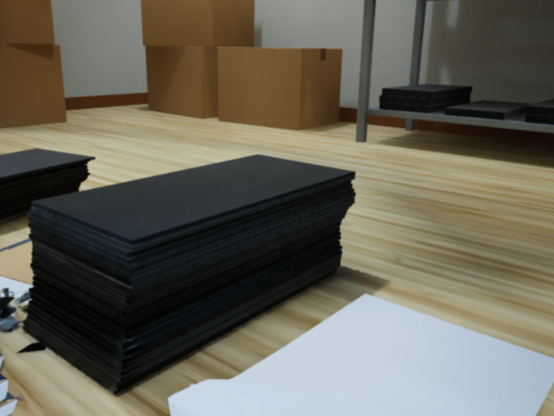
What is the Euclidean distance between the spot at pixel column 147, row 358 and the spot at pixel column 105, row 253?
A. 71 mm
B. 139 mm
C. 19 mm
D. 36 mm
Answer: B
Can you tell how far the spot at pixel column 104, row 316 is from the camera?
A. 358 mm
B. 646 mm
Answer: B
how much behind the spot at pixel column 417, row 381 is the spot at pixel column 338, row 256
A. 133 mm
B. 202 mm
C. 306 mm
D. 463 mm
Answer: C
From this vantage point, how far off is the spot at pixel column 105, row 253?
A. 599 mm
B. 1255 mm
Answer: A
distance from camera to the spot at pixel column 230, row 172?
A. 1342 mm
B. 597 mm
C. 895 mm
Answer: C
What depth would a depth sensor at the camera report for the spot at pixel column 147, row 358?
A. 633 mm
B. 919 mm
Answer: A
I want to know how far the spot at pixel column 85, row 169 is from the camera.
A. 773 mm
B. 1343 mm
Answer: B
